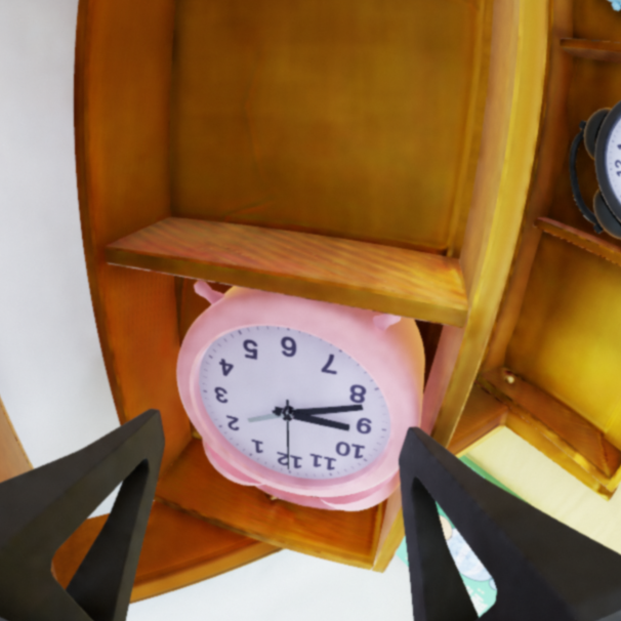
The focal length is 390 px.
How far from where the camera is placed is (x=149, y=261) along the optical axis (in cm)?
11.9

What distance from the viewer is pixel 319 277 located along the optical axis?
0.109 metres

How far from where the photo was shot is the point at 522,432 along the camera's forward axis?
267 millimetres

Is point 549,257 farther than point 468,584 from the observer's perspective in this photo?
No

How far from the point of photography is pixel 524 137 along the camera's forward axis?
0.241 ft

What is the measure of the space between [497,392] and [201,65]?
0.294 metres

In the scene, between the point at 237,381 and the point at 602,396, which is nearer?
the point at 237,381

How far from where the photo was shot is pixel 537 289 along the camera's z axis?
27.3cm

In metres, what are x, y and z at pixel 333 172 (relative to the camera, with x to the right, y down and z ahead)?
(0.008, -0.049, 0.134)

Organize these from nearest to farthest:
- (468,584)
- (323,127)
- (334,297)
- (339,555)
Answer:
1. (334,297)
2. (323,127)
3. (339,555)
4. (468,584)

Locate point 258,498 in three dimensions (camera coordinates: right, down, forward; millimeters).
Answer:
(-26, 97, 186)

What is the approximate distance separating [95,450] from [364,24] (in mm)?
147

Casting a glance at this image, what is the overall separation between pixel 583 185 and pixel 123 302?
0.291m

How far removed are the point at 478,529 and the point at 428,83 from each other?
12.7 cm

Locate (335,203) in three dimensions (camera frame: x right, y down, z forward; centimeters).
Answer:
(0.9, -3.9, 13.9)

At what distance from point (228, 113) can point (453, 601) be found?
0.172 meters

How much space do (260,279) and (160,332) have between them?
0.082m

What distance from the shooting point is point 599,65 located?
18.2 cm

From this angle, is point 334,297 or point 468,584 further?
point 468,584

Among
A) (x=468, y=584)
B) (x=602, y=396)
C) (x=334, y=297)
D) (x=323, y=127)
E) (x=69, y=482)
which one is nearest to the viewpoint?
(x=69, y=482)

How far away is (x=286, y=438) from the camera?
0.141 meters

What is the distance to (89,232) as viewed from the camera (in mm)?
116

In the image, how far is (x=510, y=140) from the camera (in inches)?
2.95
